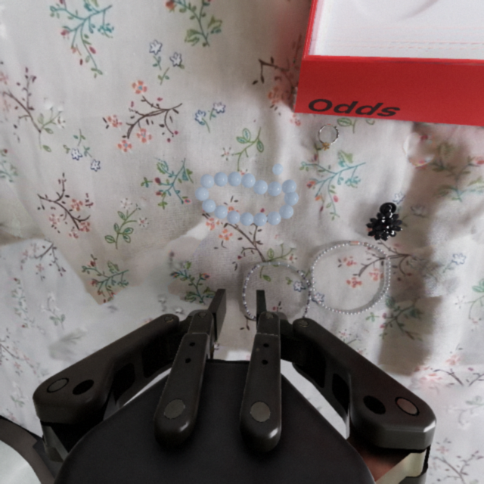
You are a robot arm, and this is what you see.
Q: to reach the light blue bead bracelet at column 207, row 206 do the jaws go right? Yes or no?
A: No
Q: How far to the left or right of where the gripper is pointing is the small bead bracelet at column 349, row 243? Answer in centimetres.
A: Right: 8.6 cm
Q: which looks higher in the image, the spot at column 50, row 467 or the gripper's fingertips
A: The gripper's fingertips
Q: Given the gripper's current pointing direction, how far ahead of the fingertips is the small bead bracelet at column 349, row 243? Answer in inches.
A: 0.3 in
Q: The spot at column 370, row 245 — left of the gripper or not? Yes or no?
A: No
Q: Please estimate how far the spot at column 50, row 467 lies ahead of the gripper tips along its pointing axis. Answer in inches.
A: 1.0 in
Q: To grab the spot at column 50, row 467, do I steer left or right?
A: Left
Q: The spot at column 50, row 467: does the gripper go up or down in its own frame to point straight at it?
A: Down
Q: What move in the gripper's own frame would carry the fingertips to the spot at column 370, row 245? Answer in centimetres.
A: Right: 10.1 cm, up: 4.6 cm, forward: 0.8 cm
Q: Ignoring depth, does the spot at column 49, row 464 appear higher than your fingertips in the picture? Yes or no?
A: No
